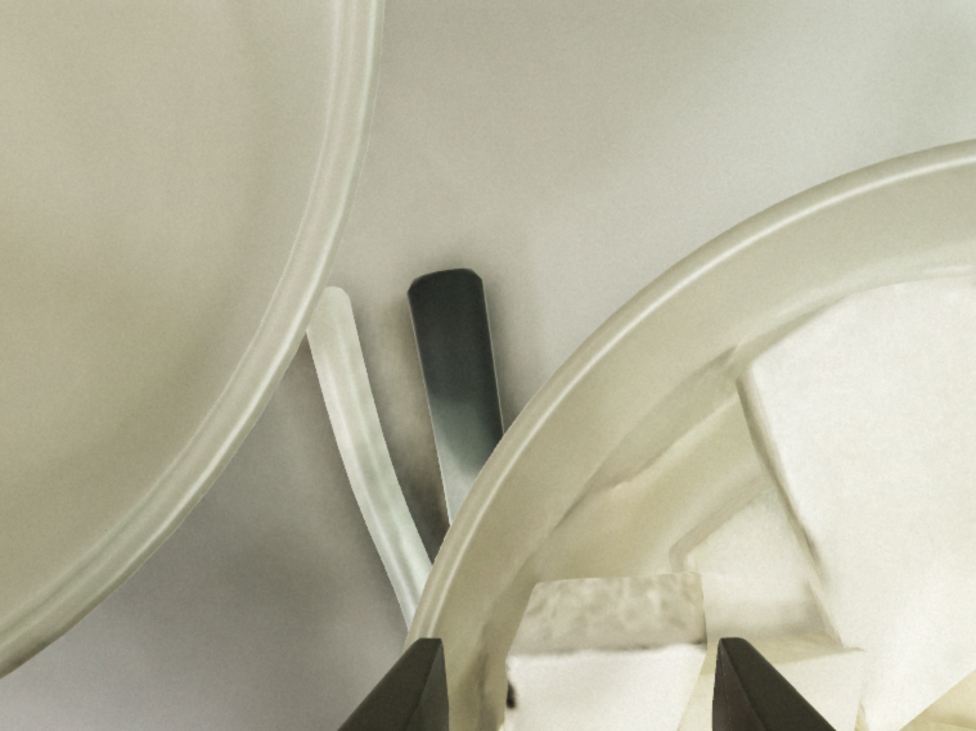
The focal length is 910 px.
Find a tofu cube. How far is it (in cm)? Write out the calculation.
Position in the image: (619, 676)
Edge pixels: (505, 664), (689, 698)
Span in pixels = √((689 - 505)² + (698 - 664)²) = 187 px
Actual span ≈ 2.7 cm
Distance from the camera = focal length × actual span / span in pixels = 910 × 2.7 / 187 = 13.1 cm
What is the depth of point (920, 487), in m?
0.14
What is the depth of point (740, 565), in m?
0.14
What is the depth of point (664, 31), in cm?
19.3
